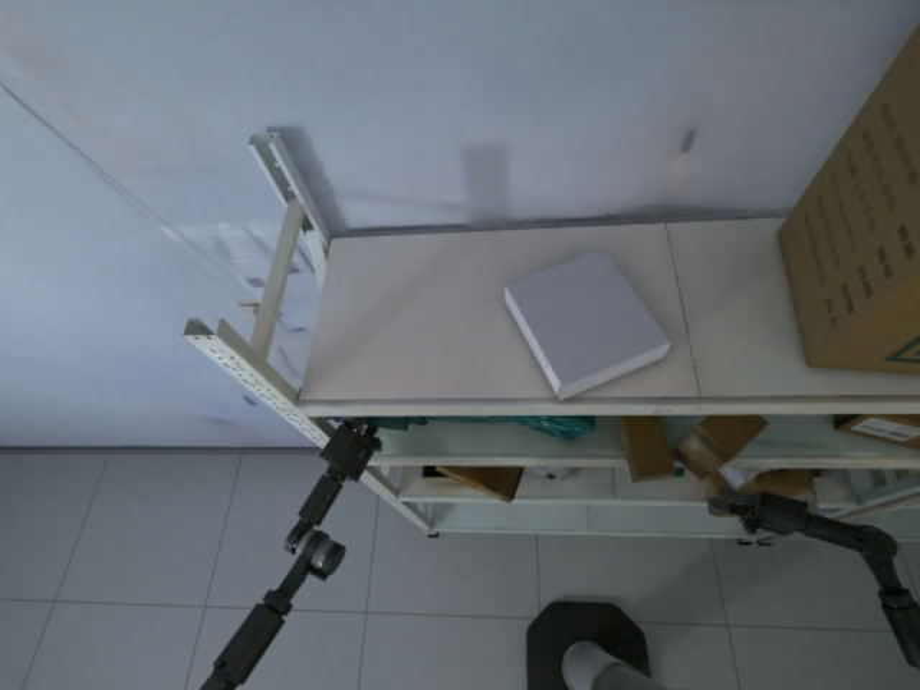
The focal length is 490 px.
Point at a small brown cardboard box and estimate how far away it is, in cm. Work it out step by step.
Position in the image: (653, 463)
Opposite edges: (623, 452), (666, 441)
Span in the image = √((666 − 623)² + (452 − 441)²) = 44 px
Physical span ≈ 9.6 cm
Distance from the camera = focal length × physical span ÷ span in the image = 490 × 9.6 ÷ 44 = 106.9 cm
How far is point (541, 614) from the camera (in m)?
2.193
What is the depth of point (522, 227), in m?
1.032
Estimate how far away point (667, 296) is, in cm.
91.7
